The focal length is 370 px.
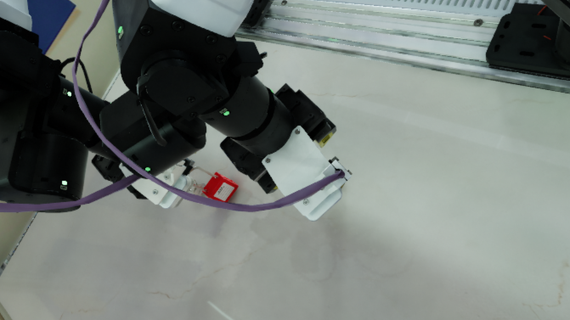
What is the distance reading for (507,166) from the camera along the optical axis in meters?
0.447

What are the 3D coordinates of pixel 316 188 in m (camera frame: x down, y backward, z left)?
(0.022, -0.287, -0.024)

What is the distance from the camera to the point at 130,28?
0.210 meters

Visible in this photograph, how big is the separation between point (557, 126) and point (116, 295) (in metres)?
0.706

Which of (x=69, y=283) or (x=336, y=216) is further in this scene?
(x=69, y=283)

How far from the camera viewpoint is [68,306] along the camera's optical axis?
69.2 cm

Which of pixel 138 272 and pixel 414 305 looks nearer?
pixel 414 305

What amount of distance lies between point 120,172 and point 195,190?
23.0cm

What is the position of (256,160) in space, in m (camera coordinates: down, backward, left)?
(0.000, -0.378, 0.029)

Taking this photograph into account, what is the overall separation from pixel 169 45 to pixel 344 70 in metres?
0.427

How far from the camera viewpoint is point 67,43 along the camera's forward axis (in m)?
0.852

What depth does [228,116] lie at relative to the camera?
0.289 m

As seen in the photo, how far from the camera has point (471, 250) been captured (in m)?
0.433

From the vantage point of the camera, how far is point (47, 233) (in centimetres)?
79.7

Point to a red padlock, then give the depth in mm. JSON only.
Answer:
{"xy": [217, 186], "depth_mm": 578}

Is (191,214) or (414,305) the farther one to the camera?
(191,214)

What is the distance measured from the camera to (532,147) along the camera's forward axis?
1.454 feet

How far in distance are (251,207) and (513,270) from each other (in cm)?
32.0
